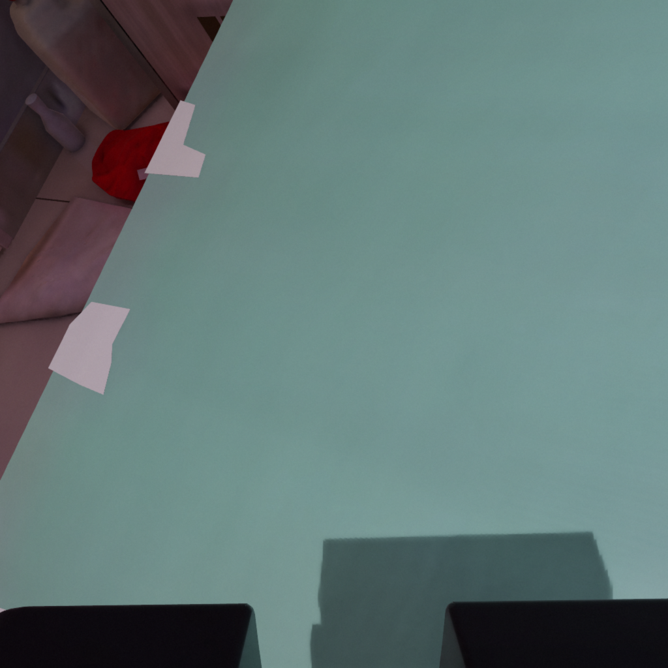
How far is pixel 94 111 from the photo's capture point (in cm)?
134.9

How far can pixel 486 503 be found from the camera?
27.4 cm

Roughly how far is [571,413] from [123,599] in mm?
210

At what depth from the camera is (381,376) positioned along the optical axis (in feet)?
1.030

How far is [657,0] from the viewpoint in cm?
34.7

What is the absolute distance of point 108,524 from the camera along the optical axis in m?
0.334

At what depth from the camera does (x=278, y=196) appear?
0.384 m

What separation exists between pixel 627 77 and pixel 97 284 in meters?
0.300

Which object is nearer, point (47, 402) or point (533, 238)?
point (533, 238)

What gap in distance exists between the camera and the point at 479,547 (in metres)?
0.268

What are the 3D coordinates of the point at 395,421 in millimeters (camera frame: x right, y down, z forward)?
(26, 38, 302)

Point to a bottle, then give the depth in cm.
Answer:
(71, 140), 134.6 cm

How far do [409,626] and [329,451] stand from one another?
79mm

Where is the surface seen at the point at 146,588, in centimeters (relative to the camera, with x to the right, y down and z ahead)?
(-8.3, 11.3, 31.2)

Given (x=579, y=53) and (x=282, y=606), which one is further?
(x=579, y=53)

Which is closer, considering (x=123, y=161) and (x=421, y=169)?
(x=421, y=169)

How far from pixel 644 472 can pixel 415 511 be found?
8.7 centimetres

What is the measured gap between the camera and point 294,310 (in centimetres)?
34.7
